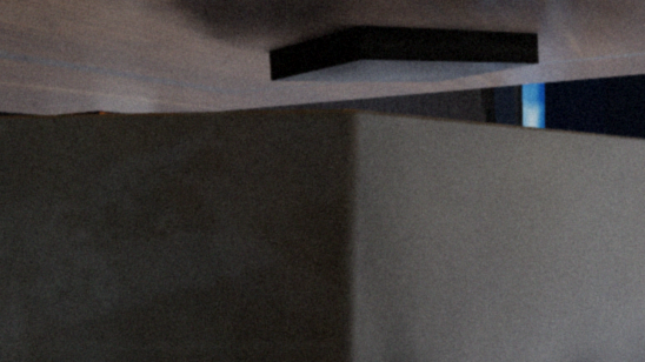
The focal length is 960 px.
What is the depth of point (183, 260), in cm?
15.7
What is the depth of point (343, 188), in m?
0.137
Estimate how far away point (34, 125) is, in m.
0.177
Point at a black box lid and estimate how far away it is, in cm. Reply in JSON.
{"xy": [364, 48], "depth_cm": 60.8}
